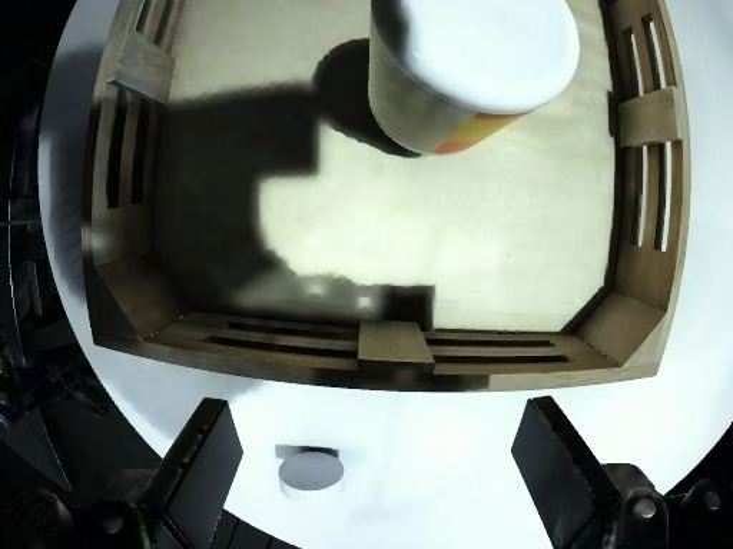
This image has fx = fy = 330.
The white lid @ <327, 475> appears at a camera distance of 16.3cm.
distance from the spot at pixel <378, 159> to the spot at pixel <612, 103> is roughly 15.5cm
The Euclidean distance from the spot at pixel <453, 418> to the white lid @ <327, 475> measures 8.3cm.
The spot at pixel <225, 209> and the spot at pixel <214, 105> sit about 5.9cm from each other.
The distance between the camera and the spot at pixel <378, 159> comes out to 15.2cm.
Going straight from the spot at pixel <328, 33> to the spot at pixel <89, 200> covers 14.4cm.
